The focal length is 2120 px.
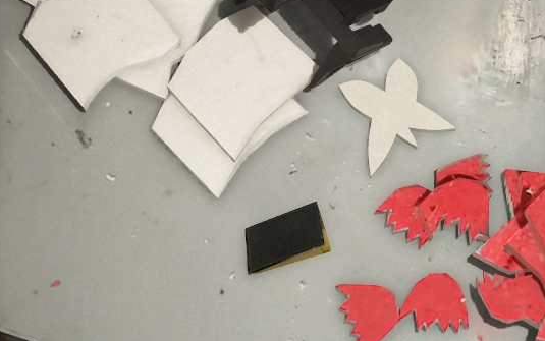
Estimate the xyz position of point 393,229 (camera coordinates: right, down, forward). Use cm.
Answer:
(10.5, 5.1, 182.7)

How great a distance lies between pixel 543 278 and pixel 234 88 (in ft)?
1.053

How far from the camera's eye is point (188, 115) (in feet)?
6.098

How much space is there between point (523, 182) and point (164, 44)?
1.107ft

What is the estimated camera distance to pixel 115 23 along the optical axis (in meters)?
1.871

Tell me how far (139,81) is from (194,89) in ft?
0.168

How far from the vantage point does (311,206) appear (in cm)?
184.4

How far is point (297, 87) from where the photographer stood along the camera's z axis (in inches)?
73.03

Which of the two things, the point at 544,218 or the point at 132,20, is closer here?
the point at 544,218

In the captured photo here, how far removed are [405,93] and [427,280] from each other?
6.71 inches

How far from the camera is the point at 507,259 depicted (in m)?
1.785

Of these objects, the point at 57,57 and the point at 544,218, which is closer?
the point at 544,218

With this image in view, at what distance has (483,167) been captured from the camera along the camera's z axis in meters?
1.843

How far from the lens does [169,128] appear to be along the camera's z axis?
1856 millimetres

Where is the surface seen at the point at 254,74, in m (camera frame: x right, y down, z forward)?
(-0.016, -0.084, 1.858)

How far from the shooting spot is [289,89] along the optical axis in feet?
6.084
